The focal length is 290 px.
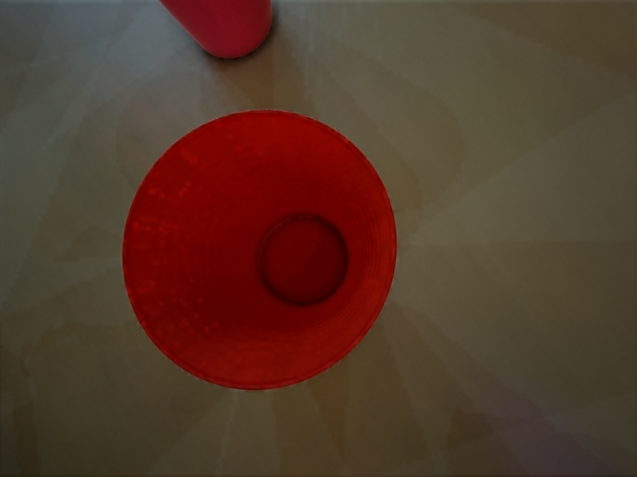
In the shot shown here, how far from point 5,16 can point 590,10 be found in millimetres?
388

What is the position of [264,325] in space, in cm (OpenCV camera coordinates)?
(-2.3, 3.6, 12.0)

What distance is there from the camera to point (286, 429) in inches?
6.05

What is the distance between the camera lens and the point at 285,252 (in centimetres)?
16.2

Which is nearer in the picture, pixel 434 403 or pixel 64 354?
pixel 434 403

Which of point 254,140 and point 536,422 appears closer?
point 254,140

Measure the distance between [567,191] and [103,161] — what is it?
27.5cm

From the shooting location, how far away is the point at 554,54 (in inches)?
6.46

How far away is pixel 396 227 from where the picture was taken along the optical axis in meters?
0.16

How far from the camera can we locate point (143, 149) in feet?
0.60

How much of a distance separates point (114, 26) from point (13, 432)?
26.5 centimetres

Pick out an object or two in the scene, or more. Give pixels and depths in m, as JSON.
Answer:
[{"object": "red cup", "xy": [266, 245], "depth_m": 0.164}]

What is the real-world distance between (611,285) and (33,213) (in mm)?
338

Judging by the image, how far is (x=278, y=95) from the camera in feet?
0.59

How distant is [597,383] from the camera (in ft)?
0.46

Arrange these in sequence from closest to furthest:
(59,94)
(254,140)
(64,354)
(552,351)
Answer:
(254,140) → (552,351) → (64,354) → (59,94)

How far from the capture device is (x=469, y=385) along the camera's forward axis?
147 mm

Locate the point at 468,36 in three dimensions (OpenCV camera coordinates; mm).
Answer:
(89, -120, 171)
